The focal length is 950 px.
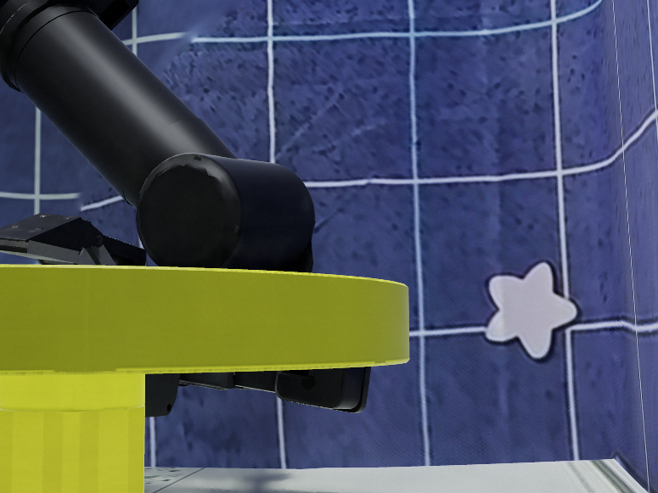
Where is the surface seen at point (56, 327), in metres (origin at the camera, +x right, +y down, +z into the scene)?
(-0.052, 0.016, 0.180)

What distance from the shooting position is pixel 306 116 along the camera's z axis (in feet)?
2.319

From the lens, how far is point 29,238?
1.411ft

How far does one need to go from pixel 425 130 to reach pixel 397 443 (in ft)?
0.760

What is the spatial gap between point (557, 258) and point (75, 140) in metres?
0.347

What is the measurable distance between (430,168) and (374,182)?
42 mm

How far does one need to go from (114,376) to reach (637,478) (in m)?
0.454

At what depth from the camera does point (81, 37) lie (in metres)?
0.637

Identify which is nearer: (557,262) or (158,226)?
(158,226)

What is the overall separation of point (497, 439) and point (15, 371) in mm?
553

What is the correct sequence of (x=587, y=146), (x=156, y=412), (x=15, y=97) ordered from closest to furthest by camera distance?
(x=156, y=412), (x=587, y=146), (x=15, y=97)

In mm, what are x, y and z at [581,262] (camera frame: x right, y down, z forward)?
(179, 11, 676)

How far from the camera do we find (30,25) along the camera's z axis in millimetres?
640

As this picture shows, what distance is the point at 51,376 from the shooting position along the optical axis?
0.827 ft

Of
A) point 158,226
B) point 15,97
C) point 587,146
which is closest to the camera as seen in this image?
point 158,226

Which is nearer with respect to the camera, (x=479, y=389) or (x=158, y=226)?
(x=158, y=226)

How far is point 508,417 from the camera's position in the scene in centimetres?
68.7

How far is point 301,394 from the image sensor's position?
513mm

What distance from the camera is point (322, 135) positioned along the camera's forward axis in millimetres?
706

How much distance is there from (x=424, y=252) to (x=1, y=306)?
53.9 cm

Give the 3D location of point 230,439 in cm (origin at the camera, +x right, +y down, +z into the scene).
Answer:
(-7.4, 14.6, 71.6)

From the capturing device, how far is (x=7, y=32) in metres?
0.640
